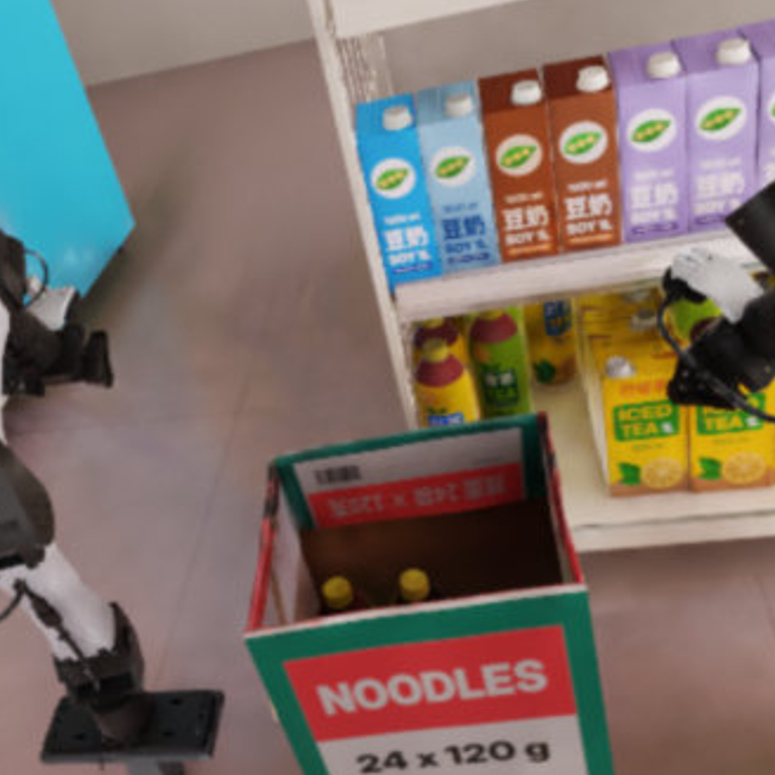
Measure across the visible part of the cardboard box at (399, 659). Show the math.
True span ≈ 29.0 cm
Edges: (262, 680), (592, 630)
Span in the image = √((592 - 262)² + (680 - 630)²) = 334 px
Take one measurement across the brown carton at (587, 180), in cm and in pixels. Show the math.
True span ≈ 20.0 cm
Edges: (575, 59), (594, 247)
Span in the image = √((594 - 575)² + (247 - 59)²) = 189 px
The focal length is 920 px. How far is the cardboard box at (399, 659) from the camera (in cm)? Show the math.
Depth = focal length · true span / span in the image = 920 · 29.0 / 334 = 79.9 cm
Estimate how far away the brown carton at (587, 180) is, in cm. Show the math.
Depth = focal length · true span / span in the image = 920 · 20.0 / 189 = 97.4 cm
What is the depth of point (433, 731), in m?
0.85
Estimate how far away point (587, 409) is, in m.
1.34
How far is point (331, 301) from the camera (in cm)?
200.3
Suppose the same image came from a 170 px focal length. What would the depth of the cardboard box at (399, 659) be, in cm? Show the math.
Depth = focal length · true span / span in the image = 170 · 29.0 / 334 = 14.8 cm
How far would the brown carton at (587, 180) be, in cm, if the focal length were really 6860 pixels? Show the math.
Depth = focal length · true span / span in the image = 6860 · 20.0 / 189 = 725.9 cm
